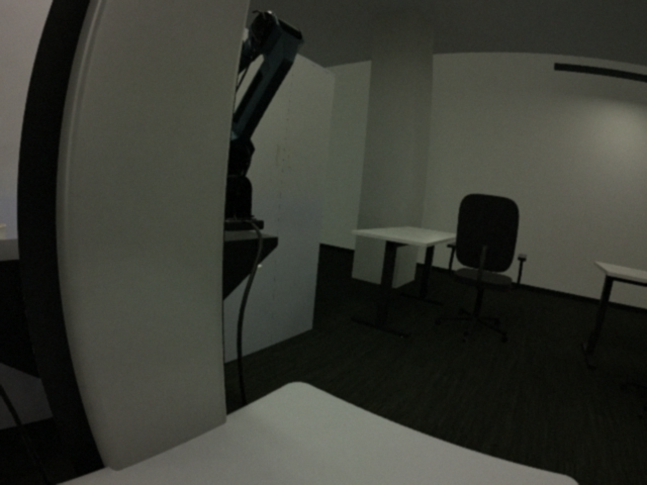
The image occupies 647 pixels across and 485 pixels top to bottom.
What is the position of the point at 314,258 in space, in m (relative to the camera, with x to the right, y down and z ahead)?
(-0.059, 0.108, 2.251)

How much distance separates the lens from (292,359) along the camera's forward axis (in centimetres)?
188.2

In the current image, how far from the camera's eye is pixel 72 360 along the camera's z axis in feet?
0.74

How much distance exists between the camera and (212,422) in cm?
31.3

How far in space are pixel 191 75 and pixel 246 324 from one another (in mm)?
1735

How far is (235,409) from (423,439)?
4.100 ft

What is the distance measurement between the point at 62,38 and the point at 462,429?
1.74 m

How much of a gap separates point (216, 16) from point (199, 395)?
37.2 centimetres

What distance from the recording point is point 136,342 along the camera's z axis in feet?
0.78

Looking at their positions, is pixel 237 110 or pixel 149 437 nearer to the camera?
pixel 149 437

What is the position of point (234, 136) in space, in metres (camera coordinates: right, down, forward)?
(-0.176, -0.208, 0.606)

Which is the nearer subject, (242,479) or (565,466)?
(242,479)

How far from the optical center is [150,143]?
0.23 metres

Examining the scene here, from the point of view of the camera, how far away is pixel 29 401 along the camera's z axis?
2.777 ft

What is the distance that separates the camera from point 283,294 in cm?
205.0

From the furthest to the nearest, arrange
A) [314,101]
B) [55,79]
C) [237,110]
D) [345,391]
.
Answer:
[314,101] > [345,391] > [237,110] > [55,79]

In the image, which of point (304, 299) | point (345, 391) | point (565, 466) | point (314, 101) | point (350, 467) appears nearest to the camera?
point (350, 467)

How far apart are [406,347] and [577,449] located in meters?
1.34

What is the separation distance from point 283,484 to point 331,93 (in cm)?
222.6

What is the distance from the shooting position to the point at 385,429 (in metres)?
0.34

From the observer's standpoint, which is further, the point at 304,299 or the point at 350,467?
the point at 304,299

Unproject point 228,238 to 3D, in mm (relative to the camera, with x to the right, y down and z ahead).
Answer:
(-151, -6, 510)

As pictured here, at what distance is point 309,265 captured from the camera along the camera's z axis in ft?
7.28
